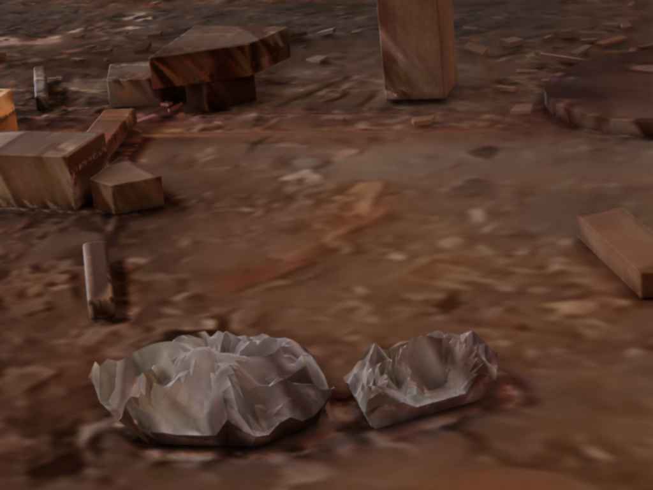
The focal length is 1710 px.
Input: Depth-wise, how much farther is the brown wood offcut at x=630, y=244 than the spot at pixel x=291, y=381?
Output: 2.8 in
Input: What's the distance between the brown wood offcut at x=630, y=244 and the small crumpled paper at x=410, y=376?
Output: 3.8 in
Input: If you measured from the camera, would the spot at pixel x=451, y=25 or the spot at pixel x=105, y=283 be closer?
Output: The spot at pixel x=105, y=283
